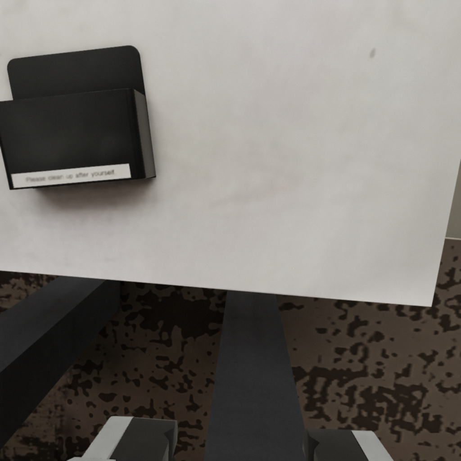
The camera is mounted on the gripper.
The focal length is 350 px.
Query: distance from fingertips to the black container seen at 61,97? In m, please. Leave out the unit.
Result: 0.296
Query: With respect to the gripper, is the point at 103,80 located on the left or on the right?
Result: left
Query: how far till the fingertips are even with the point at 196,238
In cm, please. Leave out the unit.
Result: 26.6
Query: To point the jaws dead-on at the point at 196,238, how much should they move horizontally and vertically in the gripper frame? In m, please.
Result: left 0.042; up 0.045
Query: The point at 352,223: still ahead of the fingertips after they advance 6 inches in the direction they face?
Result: Yes
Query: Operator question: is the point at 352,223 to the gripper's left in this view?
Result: No
